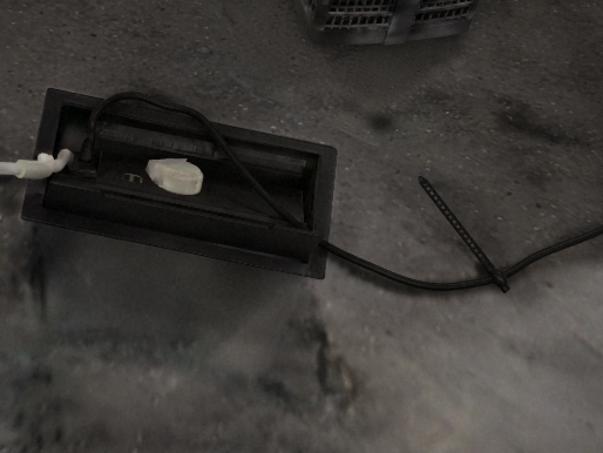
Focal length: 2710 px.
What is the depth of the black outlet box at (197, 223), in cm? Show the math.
Real size ~ 19.9 cm
Edge pixels: (45, 194), (315, 247)
Apparent size = sqrt((315 - 45)**2 + (247 - 194)**2) = 275 px
Depth = focal length * real size / apparent size = 2710 * 19.9 / 275 = 196.1 cm
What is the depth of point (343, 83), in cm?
216.3
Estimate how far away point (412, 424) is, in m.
1.95
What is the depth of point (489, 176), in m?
2.13
